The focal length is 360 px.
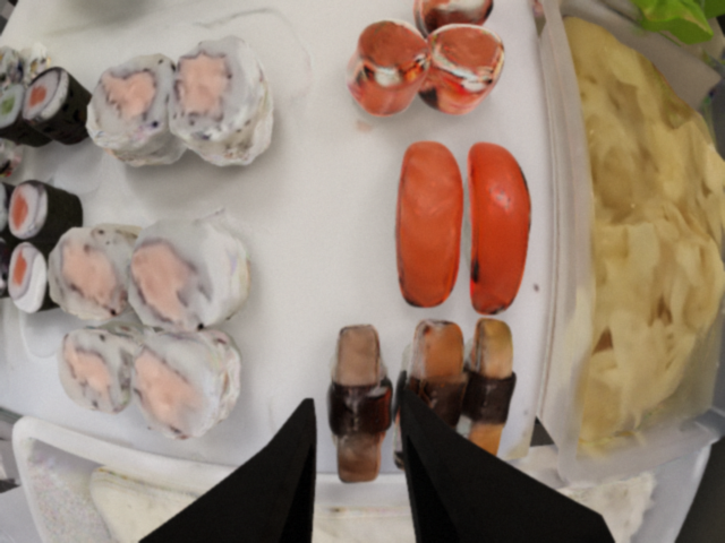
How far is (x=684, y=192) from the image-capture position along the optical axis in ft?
0.47

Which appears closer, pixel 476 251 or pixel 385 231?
pixel 476 251

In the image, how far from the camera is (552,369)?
6.19 inches

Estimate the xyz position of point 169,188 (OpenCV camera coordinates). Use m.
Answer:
(-0.088, -0.038, 0.144)

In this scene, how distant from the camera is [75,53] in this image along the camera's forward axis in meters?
0.14

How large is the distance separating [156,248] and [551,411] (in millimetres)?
186

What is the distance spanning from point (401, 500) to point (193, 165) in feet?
0.56

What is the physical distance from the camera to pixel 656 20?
0.11 meters

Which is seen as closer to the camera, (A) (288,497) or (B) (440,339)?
(A) (288,497)

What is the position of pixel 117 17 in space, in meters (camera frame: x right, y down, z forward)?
(-0.150, -0.155, 0.143)

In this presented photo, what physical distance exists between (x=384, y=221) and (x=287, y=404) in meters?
0.09

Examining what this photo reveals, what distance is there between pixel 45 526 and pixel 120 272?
0.19 metres

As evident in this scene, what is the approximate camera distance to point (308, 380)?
14.6 centimetres

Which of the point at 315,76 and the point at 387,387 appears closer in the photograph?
the point at 387,387

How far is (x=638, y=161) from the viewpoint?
0.474ft

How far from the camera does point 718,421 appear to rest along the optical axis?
5.33 inches

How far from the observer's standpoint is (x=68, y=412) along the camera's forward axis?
0.14 m

